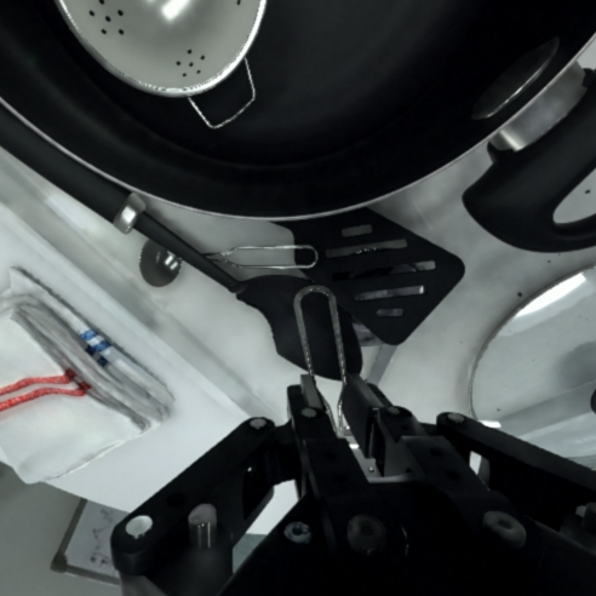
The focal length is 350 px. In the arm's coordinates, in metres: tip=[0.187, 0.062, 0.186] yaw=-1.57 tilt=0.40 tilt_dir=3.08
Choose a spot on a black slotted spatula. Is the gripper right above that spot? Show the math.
Black slotted spatula: at (393, 333)
Spot straight below the gripper: (304, 271)
Offset right in the picture ≈ 0.065 m
Offset up in the picture ≈ -0.033 m
Picture right, in the arm's axes = (cos(yaw), sin(yaw)) = (cos(-1.57), sin(-1.57)) = (0.001, -1.000)
Picture up, in the arm's axes = (-sin(yaw), cos(yaw)) = (1.000, 0.001)
Move = offset right × picture right + offset up × picture up = 0.065 × (0.001, -1.000) + (-0.033) × (1.000, 0.001) = (-0.033, -0.065) m
Target = tip + move = (0.187, 0.062) + (-0.033, -0.065) = (0.154, -0.003) m
Length of the move = √((-0.033)² + (-0.065)²) = 0.073 m
Lined up (within 0.02 m)? 0.073 ≥ 0.02, so no
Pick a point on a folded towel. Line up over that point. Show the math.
Folded towel: at (38, 423)
Spot straight below the gripper: (304, 271)
Offset right in the picture ≈ -0.237 m
Offset up in the picture ≈ -0.141 m
Picture right, in the arm's axes = (cos(yaw), sin(yaw)) = (cos(-1.57), sin(-1.57)) = (0.001, -1.000)
Picture up, in the arm's axes = (-sin(yaw), cos(yaw)) = (1.000, 0.001)
Move = offset right × picture right + offset up × picture up = -0.237 × (0.001, -1.000) + (-0.141) × (1.000, 0.001) = (-0.141, 0.237) m
Target = tip + move = (0.187, 0.062) + (-0.141, 0.237) = (0.046, 0.299) m
Length of the move = √((-0.141)² + 0.237²) = 0.276 m
Lined up before the move (within 0.02 m)? 0.276 ≥ 0.02, so no
